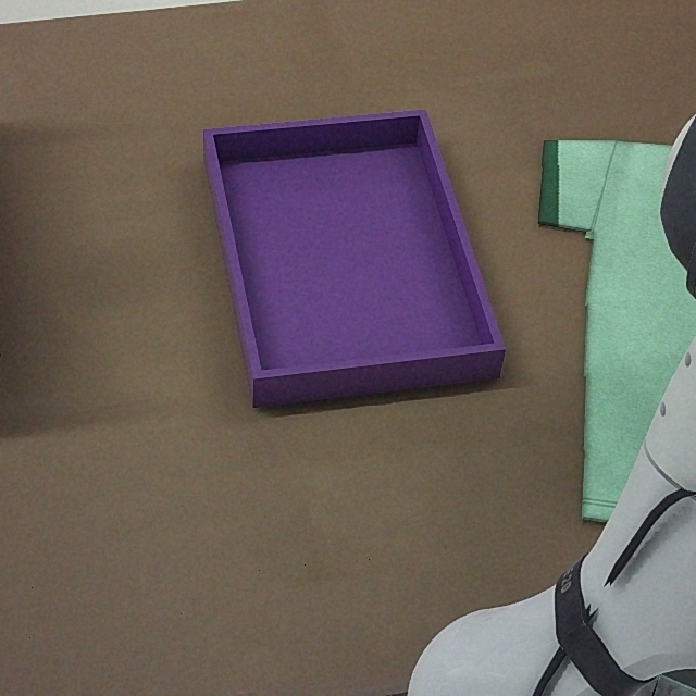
Input: More than 0.68 m between the camera and the box near 399,269? Return JSON.
Output: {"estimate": true}
Input: Find the distance between the spot at pixel 484,432 and the camera. [metres] Return JSON.
Output: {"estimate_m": 1.33}
Input: Is the spot at pixel 128,380 more than 1 m from where the picture was taken? Return JSON.
Output: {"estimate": true}
Input: The spot at pixel 164,506 or the spot at pixel 186,136, which one's closer? Return JSON.
Output: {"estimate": "spot at pixel 164,506"}
